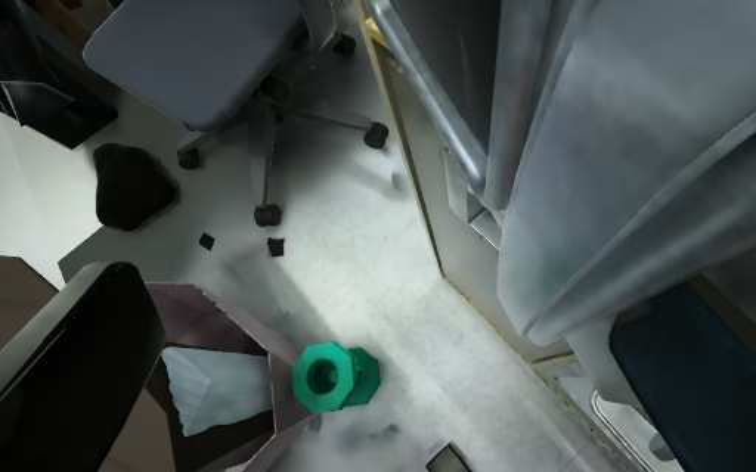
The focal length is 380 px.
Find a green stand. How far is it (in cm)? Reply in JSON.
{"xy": [324, 384], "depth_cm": 77.0}
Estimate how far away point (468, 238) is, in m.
0.467
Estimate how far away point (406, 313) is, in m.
0.933
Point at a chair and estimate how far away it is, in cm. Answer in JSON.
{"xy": [197, 46], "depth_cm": 78.4}
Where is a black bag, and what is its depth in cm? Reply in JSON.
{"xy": [118, 191], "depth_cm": 115.2}
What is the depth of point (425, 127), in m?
0.319
